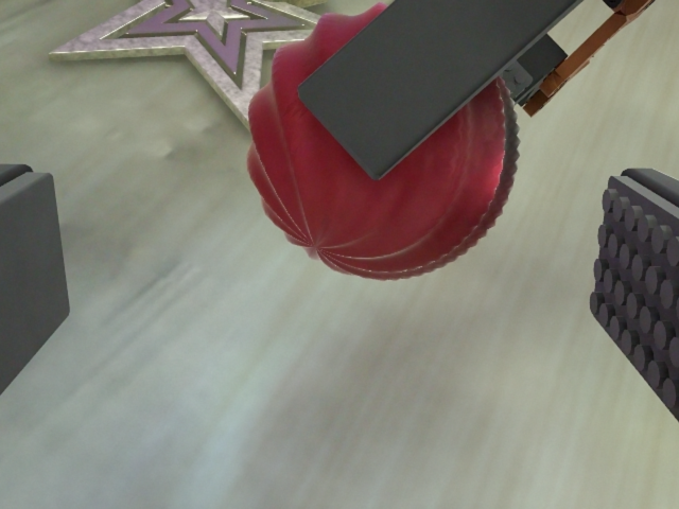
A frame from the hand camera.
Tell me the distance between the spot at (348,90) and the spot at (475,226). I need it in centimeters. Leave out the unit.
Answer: 4.1
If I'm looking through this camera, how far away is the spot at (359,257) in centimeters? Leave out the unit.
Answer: 15.0
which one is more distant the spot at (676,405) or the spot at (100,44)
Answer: spot at (100,44)
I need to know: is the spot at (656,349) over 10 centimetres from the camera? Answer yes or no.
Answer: No.
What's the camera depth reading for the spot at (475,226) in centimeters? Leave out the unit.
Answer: 15.1
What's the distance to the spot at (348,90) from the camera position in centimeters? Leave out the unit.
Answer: 12.9
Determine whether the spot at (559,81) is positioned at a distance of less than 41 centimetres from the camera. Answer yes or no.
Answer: Yes.
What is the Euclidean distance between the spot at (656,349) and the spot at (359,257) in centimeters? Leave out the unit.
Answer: 7.6
